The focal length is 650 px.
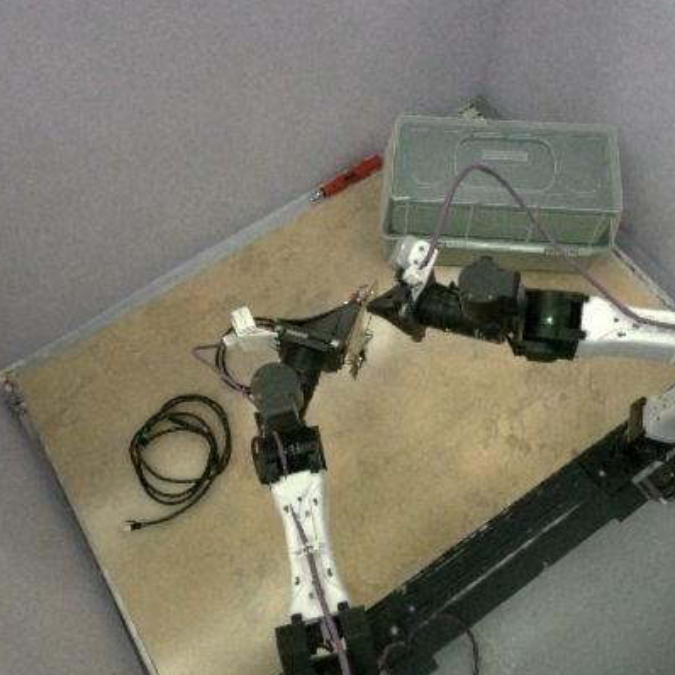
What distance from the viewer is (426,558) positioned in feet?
3.533

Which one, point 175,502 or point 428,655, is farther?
point 175,502

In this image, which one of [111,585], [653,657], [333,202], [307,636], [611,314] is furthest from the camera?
[333,202]

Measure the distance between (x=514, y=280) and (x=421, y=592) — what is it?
57.9cm

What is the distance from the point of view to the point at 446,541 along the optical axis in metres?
1.086

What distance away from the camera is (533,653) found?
1.009 m

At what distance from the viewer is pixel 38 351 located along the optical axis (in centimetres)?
126.5

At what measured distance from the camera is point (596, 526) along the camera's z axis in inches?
42.50

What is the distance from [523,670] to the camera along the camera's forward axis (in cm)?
100.1

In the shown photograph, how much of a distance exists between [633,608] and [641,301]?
0.557m

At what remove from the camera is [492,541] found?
3.541 ft

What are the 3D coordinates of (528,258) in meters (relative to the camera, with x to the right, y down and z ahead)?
(0.361, -0.149, 1.231)

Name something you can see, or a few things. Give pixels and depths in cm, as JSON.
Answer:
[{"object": "coiled black cable", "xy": [199, 399], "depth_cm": 119.0}, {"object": "metal key holder plate", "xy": [355, 360], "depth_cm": 102.4}, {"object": "red electric screwdriver", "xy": [333, 189], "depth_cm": 136.8}]

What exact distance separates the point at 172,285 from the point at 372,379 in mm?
451

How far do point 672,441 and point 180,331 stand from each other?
2.862 feet

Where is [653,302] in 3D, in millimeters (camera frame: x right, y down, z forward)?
(606, -67, 1246)

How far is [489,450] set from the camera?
1.145 metres

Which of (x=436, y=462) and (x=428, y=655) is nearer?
(x=428, y=655)
